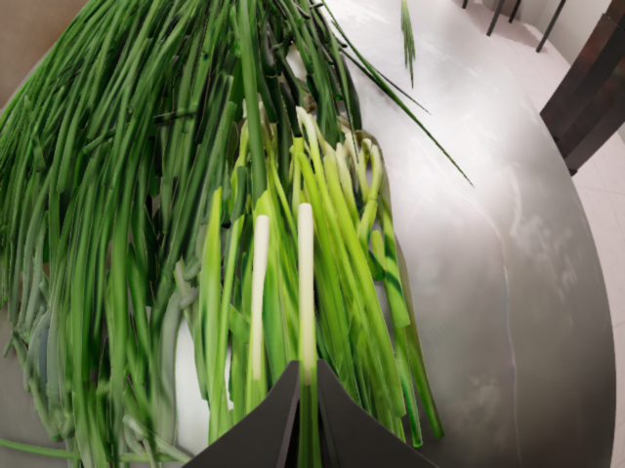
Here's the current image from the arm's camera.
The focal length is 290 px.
| the green onion at <257, 374> vertical misalignment, end effector frame | 8 mm down |
| hand lateral shift for the green onion at <257, 374> | 21 mm to the left |
| the green onion at <257, 374> z distance from camera | 108 mm |
